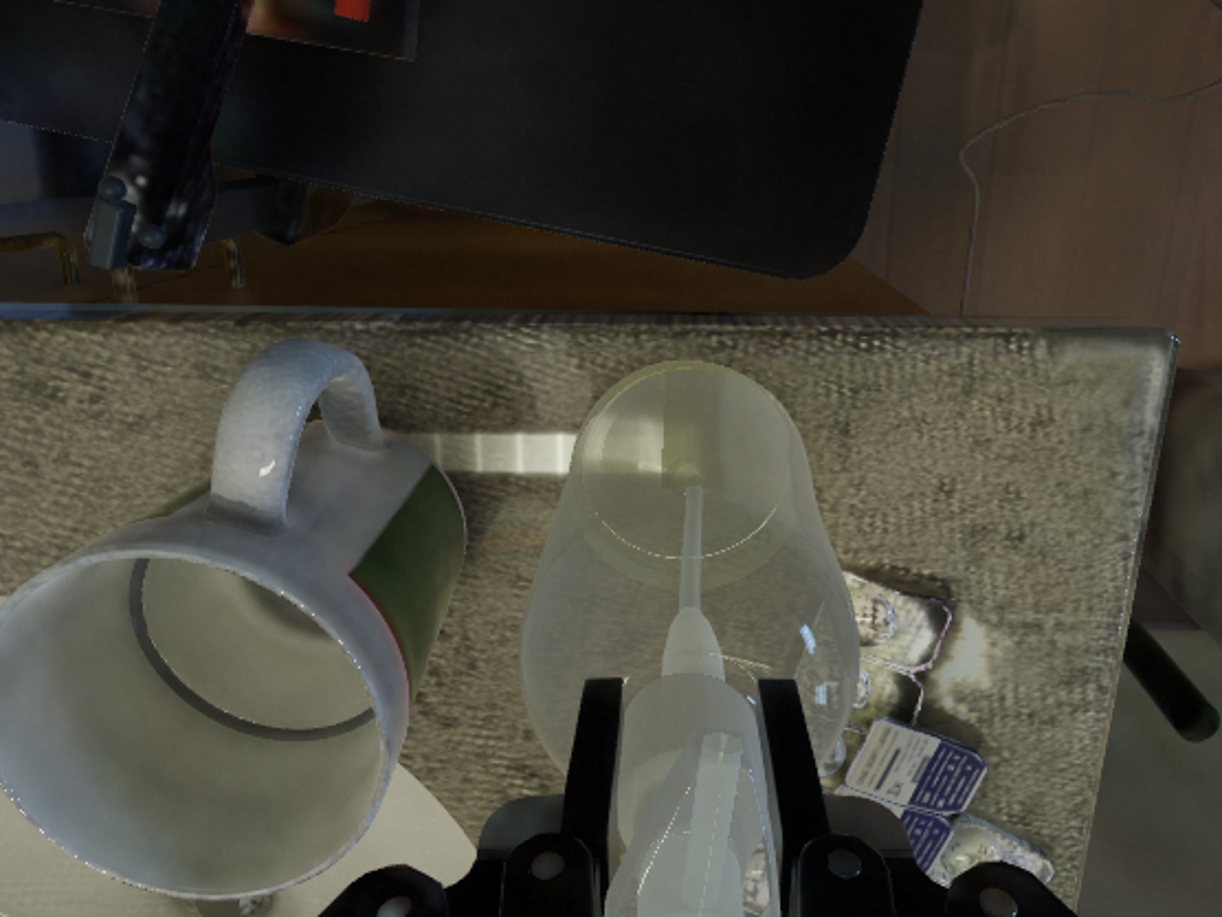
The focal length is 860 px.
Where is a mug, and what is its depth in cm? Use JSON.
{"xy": [251, 676], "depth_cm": 25.9}
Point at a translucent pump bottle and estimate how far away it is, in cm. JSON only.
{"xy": [689, 544], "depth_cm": 16.2}
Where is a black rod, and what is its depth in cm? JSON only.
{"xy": [1174, 695], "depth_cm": 86.3}
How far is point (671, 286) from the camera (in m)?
0.48
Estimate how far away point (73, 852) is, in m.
0.20
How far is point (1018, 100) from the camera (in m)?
1.10
